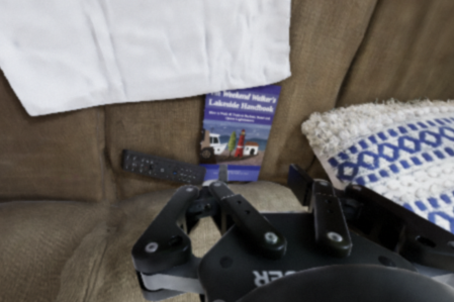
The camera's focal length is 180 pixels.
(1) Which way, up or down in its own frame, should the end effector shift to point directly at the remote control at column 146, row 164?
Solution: down
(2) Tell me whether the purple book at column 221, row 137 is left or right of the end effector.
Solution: left
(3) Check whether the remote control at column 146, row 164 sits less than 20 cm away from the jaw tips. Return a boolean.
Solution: False
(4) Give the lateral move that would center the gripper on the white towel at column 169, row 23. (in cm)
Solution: left 12.3
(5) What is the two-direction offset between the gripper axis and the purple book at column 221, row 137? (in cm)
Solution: left 3.6 and down 2.2
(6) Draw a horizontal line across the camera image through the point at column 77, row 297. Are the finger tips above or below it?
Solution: Above
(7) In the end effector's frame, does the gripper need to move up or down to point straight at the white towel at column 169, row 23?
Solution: up
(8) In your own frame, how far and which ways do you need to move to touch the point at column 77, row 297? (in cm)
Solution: left 25.0, down 21.5 and forward 0.9
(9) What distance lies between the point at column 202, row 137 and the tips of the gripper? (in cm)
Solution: 23.1
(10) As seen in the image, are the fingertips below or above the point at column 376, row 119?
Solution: Below
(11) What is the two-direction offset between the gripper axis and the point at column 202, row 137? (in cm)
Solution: left 7.7 and down 2.0
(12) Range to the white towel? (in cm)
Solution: 29.3
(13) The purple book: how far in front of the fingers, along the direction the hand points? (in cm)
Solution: 22.6
